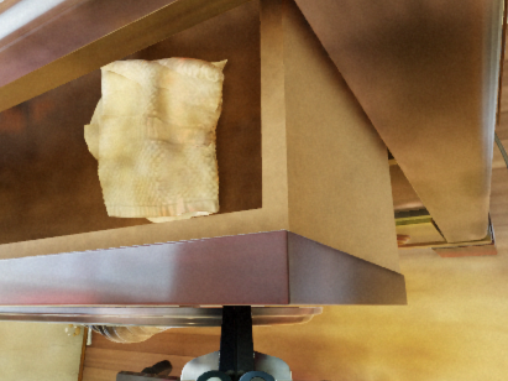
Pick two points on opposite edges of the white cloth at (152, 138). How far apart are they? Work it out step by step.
Real size ≈ 13.9 cm
Edge pixels: (148, 220), (157, 60)
Size in pixels = √((157 − 148)² + (220 − 60)²) = 160 px
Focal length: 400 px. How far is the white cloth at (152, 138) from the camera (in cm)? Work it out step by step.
Depth = focal length × real size ÷ size in pixels = 400 × 13.9 ÷ 160 = 34.8 cm
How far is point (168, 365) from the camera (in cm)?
103.3
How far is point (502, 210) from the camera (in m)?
0.766
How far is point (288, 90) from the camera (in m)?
0.123
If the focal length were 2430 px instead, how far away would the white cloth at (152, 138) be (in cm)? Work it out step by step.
Depth = focal length × real size ÷ size in pixels = 2430 × 13.9 ÷ 160 = 211.1 cm
